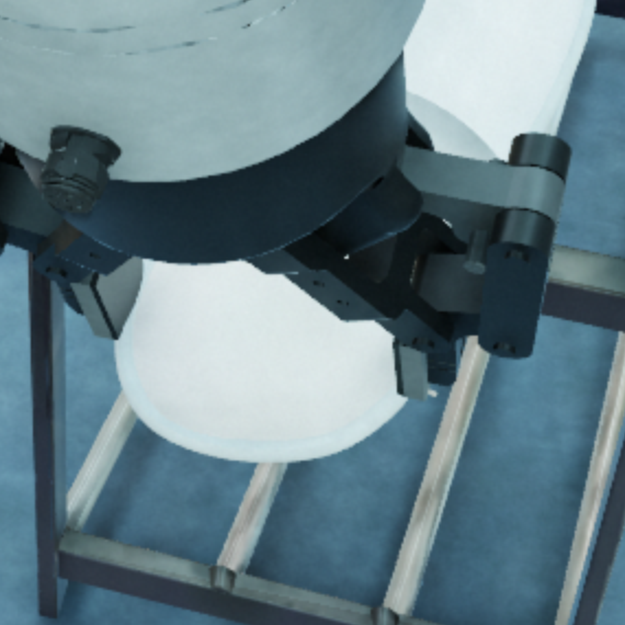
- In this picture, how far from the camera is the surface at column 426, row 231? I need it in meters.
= 0.407
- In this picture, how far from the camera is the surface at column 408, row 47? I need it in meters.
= 0.533
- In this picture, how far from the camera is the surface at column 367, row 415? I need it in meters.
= 0.445
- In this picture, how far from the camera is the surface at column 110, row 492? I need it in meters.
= 0.695
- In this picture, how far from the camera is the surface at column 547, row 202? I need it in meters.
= 0.360
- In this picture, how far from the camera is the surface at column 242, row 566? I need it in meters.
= 0.631
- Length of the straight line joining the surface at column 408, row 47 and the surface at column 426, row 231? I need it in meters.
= 0.139
